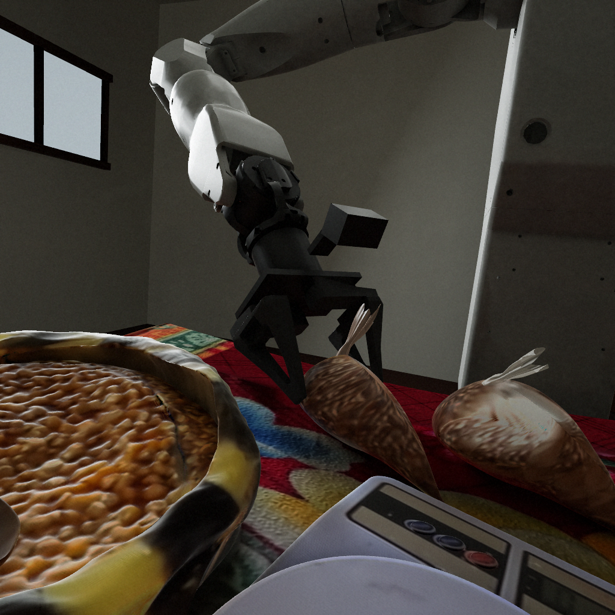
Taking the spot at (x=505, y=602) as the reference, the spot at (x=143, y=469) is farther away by 6.0 centimetres.
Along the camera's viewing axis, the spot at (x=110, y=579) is 12.3 centimetres out.
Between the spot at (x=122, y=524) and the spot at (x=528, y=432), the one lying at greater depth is the spot at (x=528, y=432).
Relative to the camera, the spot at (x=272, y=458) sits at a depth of 29.0 centimetres.
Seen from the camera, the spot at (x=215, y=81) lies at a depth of 56.1 centimetres.
